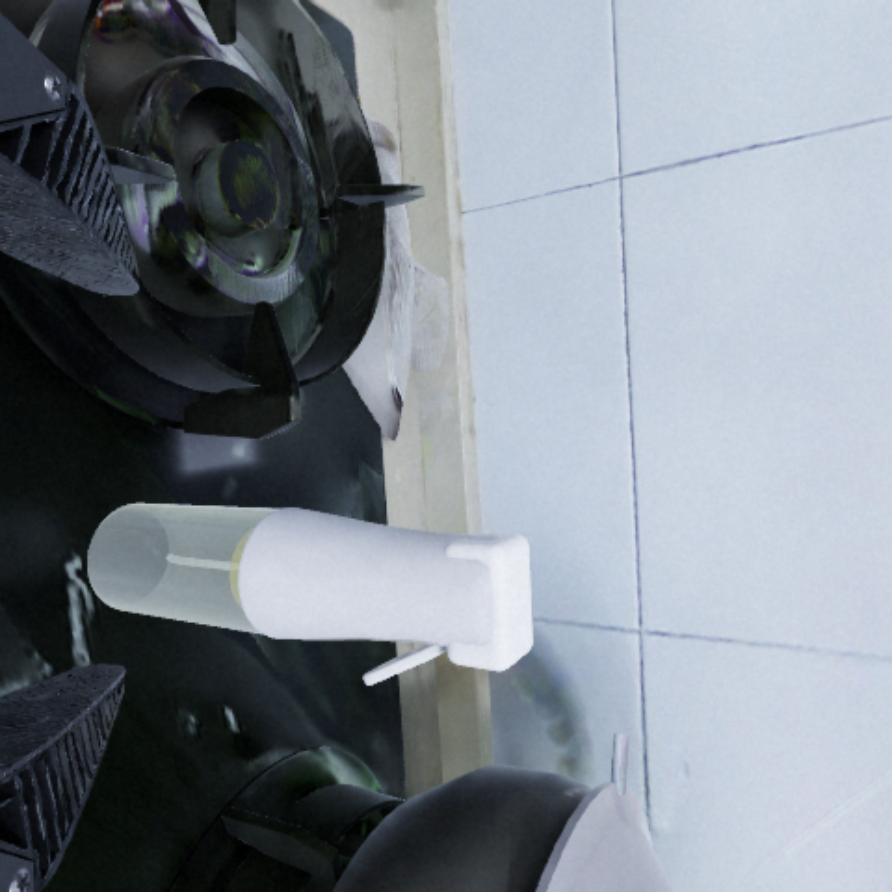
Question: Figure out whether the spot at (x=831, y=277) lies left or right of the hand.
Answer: I'd say right.

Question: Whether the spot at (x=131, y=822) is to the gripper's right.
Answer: Nope

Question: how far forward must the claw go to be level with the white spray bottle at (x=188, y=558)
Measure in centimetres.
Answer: It's 7.5 cm.

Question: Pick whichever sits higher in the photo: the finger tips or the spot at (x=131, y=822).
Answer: The finger tips are higher in the photo.

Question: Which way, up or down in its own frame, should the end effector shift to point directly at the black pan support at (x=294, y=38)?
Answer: It's up in the gripper's frame.

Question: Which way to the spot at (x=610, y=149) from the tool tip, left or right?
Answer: Confirmed: right.

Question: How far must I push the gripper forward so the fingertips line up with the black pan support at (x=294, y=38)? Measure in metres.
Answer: About 0.157 m, forward only.

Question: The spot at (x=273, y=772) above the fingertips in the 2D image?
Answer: Nope.

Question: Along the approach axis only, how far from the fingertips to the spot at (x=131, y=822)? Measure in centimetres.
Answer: 13.3 cm from the fingertips.

